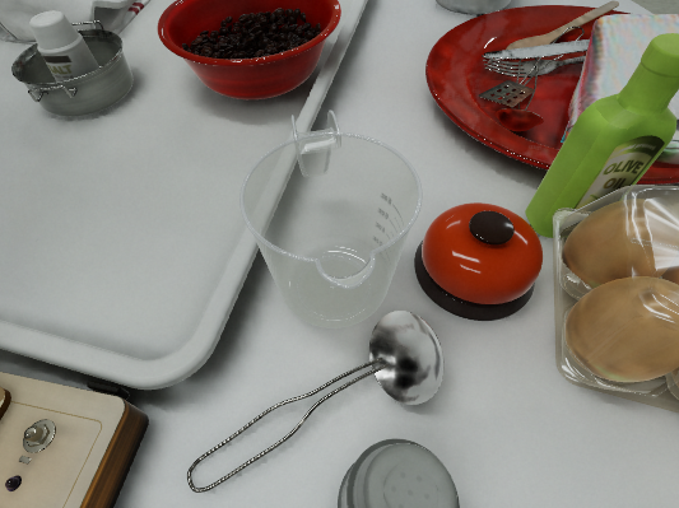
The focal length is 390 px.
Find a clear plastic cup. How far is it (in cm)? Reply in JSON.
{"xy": [328, 245], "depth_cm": 26.3}
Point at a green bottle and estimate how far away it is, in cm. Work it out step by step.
Position in the image: (603, 141)
Edge pixels: (586, 109), (652, 163)
Apparent span = sqrt((652 - 586)^2 + (163 - 109)^2) = 85 px
True span: about 4.5 cm
Depth = focal length * true span / apparent span = 390 * 4.5 / 85 = 20.6 cm
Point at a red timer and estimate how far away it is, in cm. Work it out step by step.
Position in the image: (457, 268)
Edge pixels: (458, 316), (497, 205)
Apparent span = sqrt((497 - 458)^2 + (316 - 205)^2) = 118 px
True span: about 6.9 cm
Depth = focal length * true span / apparent span = 390 * 6.9 / 118 = 22.8 cm
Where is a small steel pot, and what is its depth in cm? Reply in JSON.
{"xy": [52, 92], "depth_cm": 34.4}
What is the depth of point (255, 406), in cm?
20.7
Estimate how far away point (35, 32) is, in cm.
33.2
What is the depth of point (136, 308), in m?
0.242
